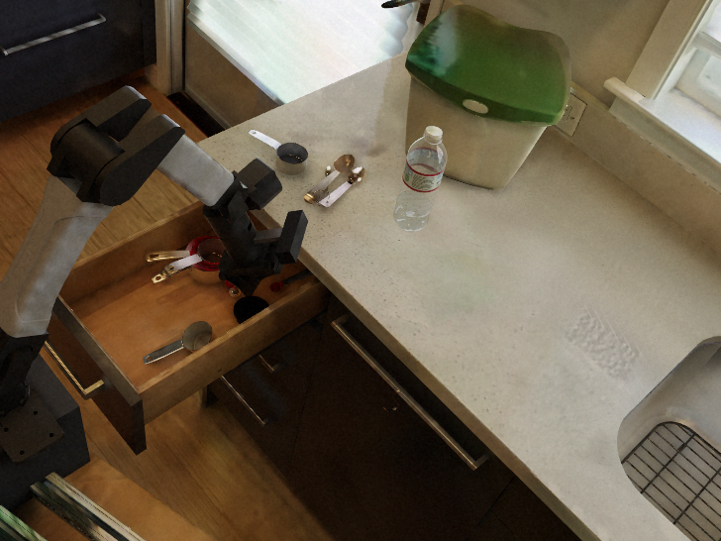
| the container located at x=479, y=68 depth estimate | 1.32 m |
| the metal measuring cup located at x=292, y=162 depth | 1.42 m |
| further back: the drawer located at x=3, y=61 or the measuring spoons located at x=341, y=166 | the drawer |
